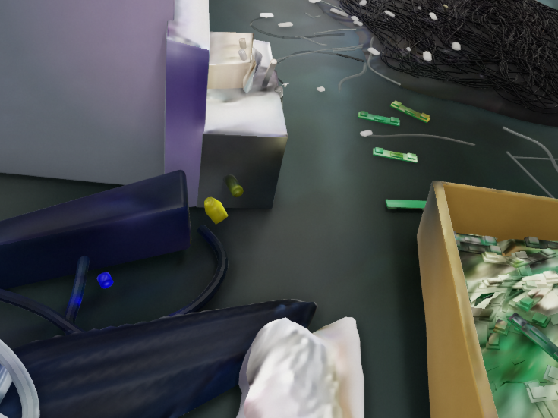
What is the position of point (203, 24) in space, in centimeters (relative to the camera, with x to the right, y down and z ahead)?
(-5.0, -11.7, 37.0)

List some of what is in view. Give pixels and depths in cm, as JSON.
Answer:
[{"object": "light grey box", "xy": [14, 85], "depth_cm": 37.9}]

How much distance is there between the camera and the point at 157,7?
34.6cm

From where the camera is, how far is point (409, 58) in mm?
647

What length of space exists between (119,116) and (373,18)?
1.325 feet

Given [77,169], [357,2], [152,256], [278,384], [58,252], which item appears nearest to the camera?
[278,384]

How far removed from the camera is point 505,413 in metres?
0.347

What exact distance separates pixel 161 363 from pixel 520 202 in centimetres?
28.2

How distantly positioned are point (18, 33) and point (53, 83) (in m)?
0.039

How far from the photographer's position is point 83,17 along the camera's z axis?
0.348 metres

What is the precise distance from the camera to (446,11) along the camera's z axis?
0.723m

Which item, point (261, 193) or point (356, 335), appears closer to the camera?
point (356, 335)

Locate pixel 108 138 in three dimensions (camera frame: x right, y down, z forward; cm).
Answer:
(-12.7, -5.3, 41.4)

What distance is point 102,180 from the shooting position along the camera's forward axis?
44.4cm

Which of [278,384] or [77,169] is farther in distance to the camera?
[77,169]

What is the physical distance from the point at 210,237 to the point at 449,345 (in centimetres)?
18.2

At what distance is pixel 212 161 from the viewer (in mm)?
414

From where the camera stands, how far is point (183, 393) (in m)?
0.325
